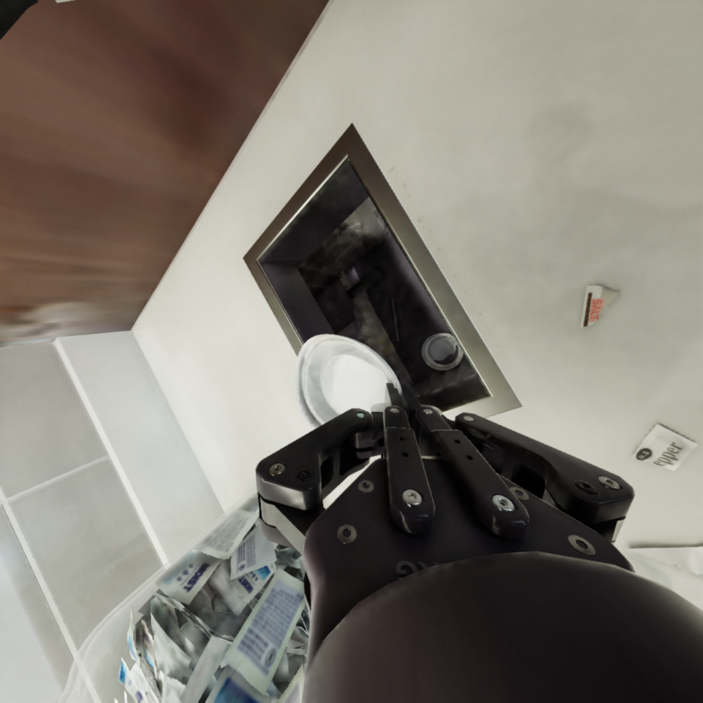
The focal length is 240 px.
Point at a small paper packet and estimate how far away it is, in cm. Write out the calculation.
Location: (671, 456)
Opposite edges: (657, 465), (673, 432)
Size in the image = √((673 − 657)² + (465 − 432)²) = 37 px
True size ≈ 2.6 cm
Distance = focal length × true size ÷ size in the image = 240 × 2.6 ÷ 37 = 16.9 cm
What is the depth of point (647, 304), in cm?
15.3
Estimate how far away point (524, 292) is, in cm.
18.0
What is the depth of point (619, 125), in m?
0.143
